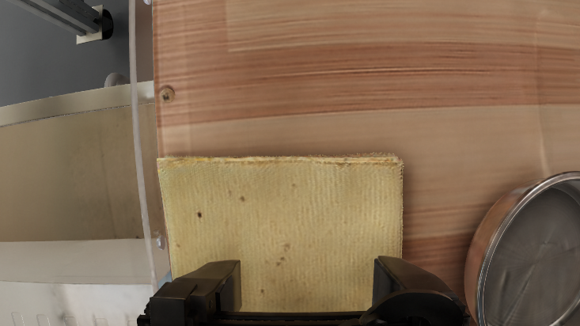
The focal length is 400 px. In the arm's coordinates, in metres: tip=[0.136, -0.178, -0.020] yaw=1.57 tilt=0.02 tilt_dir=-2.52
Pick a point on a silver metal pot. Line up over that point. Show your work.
Silver metal pot: pixel (566, 225)
Going straight down, the gripper lands at: (301, 267)
Error right in the picture ≈ 0.139 m
Error up in the picture ≈ 0.014 m
Picture right, in the arm's axes = (cos(yaw), sin(yaw)) = (cos(1.57), sin(1.57)) = (0.001, 1.000)
Picture up, in the arm's axes = (-sin(yaw), cos(yaw)) = (-1.000, 0.001)
Move = error right × picture right + error up × picture up = 0.139 × (0.001, 1.000) + 0.014 × (-1.000, 0.001) = (-0.014, 0.139) m
Goal = tip + move = (0.136, -0.178) + (-0.014, 0.139) = (0.122, -0.039) m
Distance to move = √((-0.014)² + 0.139²) = 0.140 m
Lined up to begin with (within 0.02 m)? 0.140 ≥ 0.02, so no
